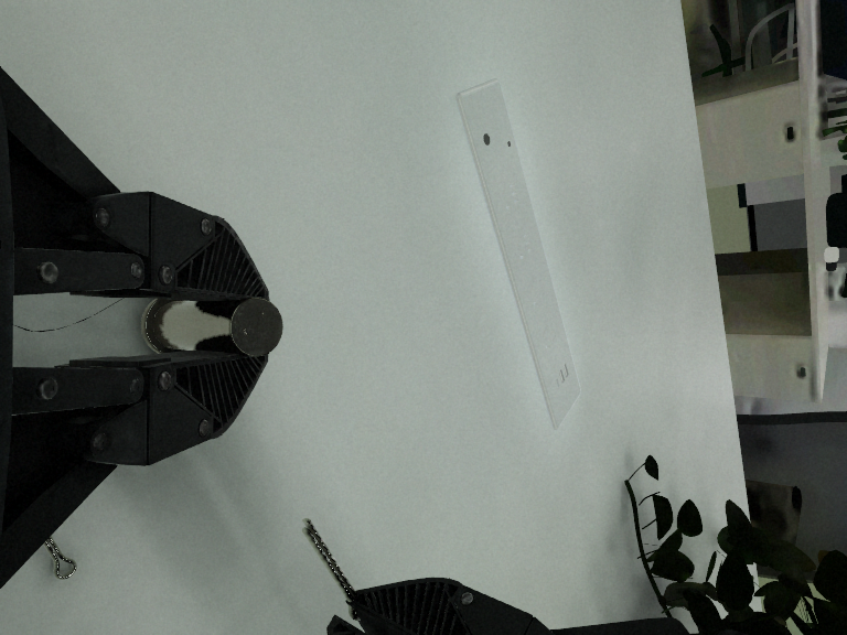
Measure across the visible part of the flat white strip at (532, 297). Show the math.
Real span ≈ 28.8 cm
Edge pixels: (476, 86), (564, 417)
Span in pixels = √((564 - 476)² + (417 - 86)²) = 342 px
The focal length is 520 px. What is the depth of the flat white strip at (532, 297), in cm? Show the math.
Depth = focal length × real span / span in pixels = 520 × 28.8 / 342 = 43.8 cm
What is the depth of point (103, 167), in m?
0.19
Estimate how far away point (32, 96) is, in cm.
17.7
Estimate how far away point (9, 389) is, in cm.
7.2
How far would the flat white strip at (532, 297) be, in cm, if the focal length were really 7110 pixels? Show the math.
Depth = focal length × real span / span in pixels = 7110 × 28.8 / 342 = 598.7 cm
